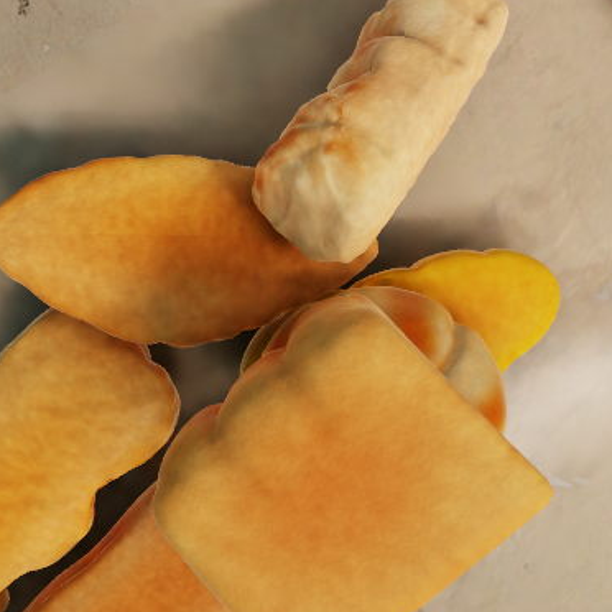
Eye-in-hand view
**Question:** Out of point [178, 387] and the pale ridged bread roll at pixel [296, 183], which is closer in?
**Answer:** the pale ridged bread roll at pixel [296, 183]

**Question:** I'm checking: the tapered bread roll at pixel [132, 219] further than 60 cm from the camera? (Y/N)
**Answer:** N

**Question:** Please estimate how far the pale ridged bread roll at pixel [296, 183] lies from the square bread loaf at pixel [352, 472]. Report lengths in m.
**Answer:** 0.089 m

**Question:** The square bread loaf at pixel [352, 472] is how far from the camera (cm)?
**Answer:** 18.9 cm

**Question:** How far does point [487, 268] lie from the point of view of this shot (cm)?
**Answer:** 28.0 cm

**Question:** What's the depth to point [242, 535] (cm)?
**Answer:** 19.2 cm

